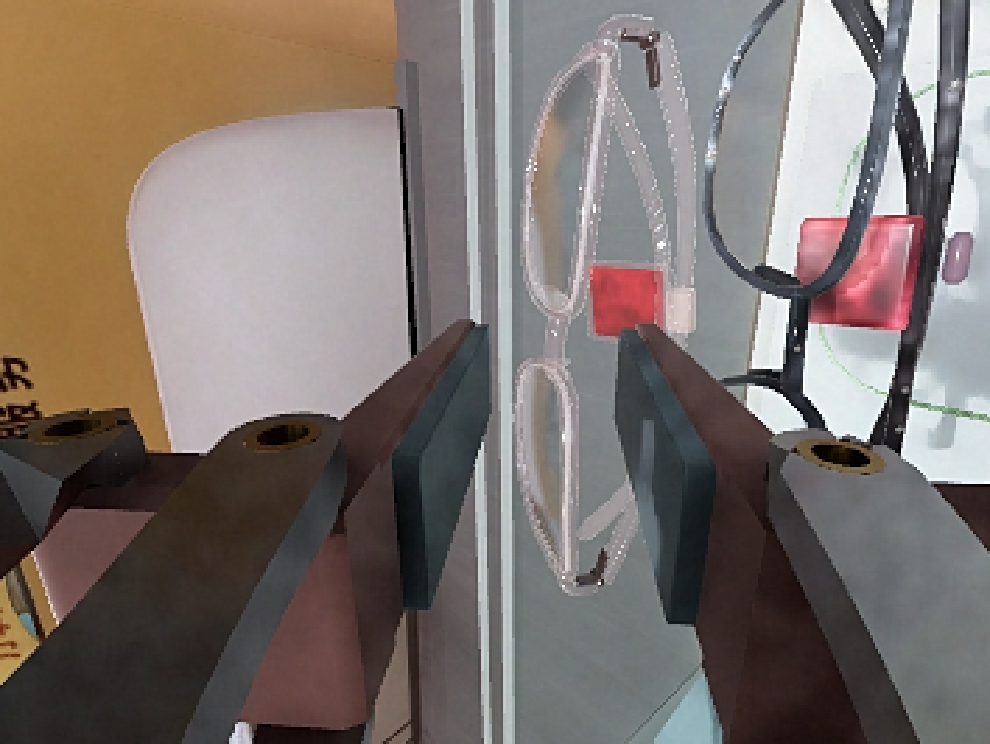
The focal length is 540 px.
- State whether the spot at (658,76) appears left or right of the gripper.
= right
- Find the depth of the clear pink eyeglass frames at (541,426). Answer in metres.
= 0.145
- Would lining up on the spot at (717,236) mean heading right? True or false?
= true
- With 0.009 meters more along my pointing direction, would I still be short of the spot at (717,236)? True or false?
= true
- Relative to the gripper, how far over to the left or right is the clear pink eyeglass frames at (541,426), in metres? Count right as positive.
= -0.003
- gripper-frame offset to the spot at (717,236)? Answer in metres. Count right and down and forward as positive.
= [0.036, -0.026, 0.021]
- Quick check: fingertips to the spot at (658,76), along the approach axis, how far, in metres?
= 0.027
